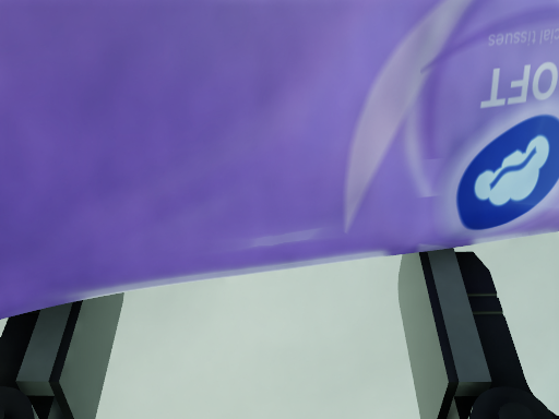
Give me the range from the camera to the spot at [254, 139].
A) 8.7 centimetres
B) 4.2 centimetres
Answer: A) 8.7 centimetres
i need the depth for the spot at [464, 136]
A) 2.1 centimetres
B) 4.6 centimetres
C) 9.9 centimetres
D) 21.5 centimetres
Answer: C) 9.9 centimetres
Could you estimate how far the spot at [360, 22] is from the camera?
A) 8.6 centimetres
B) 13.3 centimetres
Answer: A) 8.6 centimetres
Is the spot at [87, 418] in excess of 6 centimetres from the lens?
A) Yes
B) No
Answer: A) Yes
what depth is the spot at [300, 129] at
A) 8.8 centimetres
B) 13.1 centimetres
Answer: A) 8.8 centimetres
